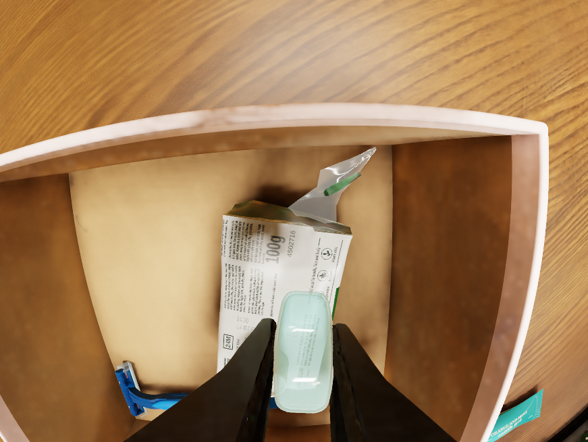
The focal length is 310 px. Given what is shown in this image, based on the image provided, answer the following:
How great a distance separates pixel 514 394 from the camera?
0.189 m

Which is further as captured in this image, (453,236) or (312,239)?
(312,239)

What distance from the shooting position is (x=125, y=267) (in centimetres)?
15.6

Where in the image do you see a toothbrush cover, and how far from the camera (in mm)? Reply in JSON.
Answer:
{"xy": [304, 380], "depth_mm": 71}

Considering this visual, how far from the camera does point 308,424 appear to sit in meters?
0.180

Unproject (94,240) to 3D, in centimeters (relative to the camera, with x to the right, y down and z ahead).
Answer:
(-11.4, 1.1, 15.2)

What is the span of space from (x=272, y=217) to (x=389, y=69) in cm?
9.6

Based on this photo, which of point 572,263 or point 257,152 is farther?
point 572,263

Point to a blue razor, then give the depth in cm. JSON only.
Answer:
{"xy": [133, 401], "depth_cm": 16.1}

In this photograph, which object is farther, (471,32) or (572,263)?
(572,263)

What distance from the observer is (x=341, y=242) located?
0.128 meters

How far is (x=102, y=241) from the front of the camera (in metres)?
0.153

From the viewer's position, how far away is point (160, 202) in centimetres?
14.9

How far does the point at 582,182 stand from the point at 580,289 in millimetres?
90

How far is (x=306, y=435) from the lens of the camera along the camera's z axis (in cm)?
17.1

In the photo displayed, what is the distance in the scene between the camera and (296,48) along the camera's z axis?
0.455 ft

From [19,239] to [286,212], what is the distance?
12.9 cm

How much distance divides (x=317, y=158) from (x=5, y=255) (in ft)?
0.508

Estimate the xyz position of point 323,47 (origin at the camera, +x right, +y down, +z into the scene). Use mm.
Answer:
(14, -87, 139)
